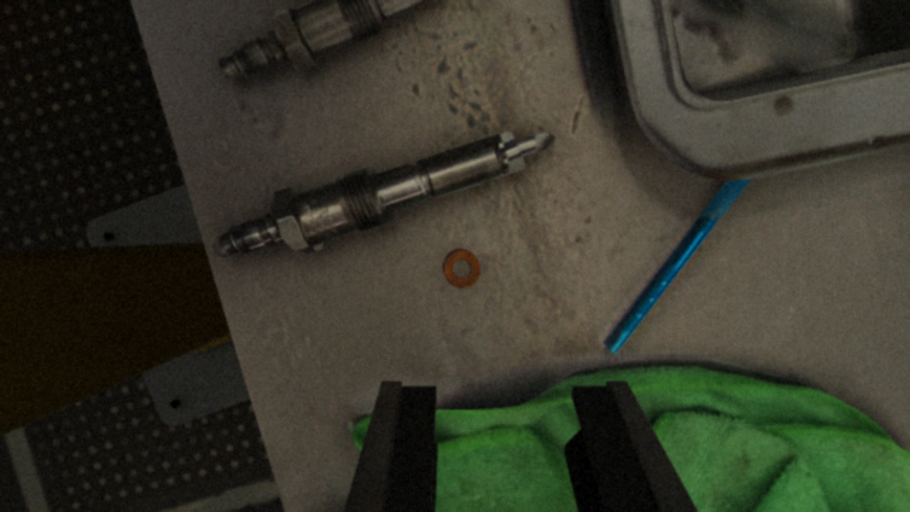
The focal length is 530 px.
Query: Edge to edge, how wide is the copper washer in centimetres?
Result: 1.5 centimetres.
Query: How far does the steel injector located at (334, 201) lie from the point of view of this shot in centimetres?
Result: 19.7 centimetres.
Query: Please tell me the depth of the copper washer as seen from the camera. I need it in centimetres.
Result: 21.4 centimetres.
